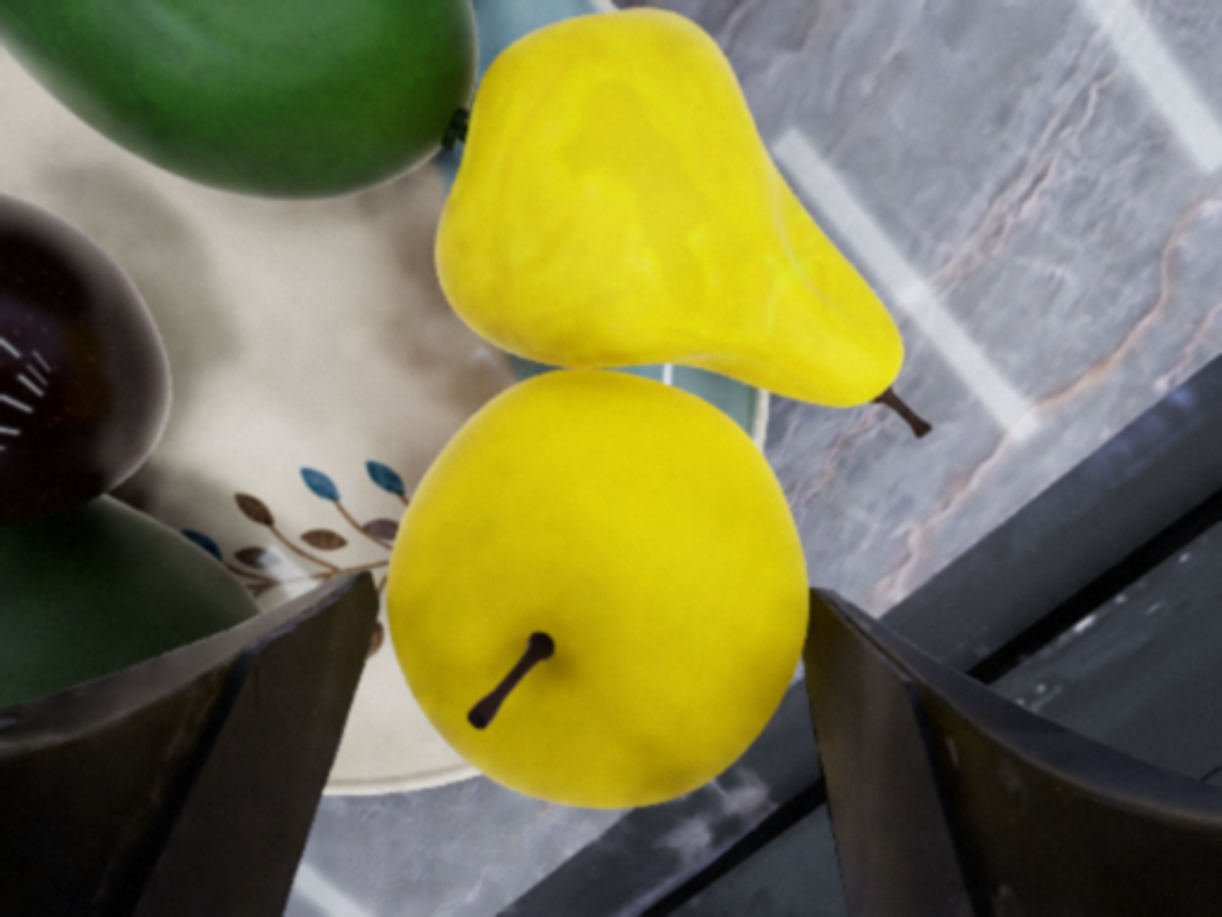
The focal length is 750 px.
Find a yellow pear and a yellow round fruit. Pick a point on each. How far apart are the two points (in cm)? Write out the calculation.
Yellow pear: pixel (605, 158), depth ≈ 10.7 cm
Yellow round fruit: pixel (531, 595), depth ≈ 11.3 cm
Offset across the image ≈ 6.5 cm
Depth offset = 11.3 − 10.7 = 0.6 cm
Straight-line distance = √(offset across the image² + depth offset²) = √(6.5² + 0.6²) = 6.5 cm
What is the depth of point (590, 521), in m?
0.110
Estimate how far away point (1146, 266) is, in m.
0.174
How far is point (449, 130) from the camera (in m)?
0.135
